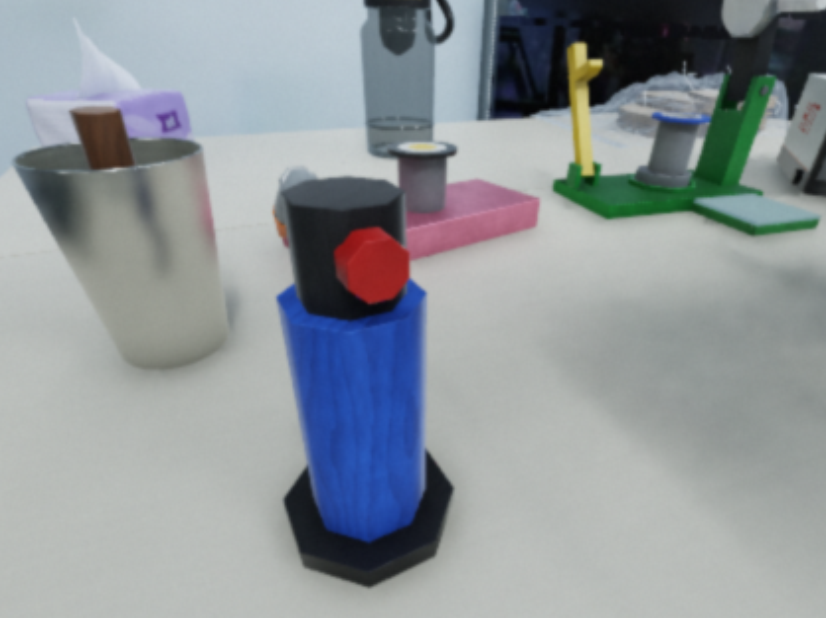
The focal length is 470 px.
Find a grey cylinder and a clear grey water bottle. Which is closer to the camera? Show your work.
Grey cylinder: at (421, 156), depth ≈ 28.4 cm
Clear grey water bottle: at (388, 52), depth ≈ 48.5 cm
Depths: 28.4 < 48.5
Closer to the camera: grey cylinder
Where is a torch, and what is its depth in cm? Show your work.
Pixel: (376, 427)
Edge pixels: (290, 378), (426, 373)
Apparent span = √((426 − 290)² + (378 − 373)²) = 136 px
True span ≈ 3.1 cm
Depth = focal length × true span ÷ apparent span = 470 × 3.1 ÷ 136 = 10.7 cm
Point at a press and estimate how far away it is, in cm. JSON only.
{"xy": [726, 200], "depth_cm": 38.8}
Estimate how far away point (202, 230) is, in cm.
18.2
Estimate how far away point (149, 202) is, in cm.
16.0
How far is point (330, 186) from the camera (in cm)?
9.3
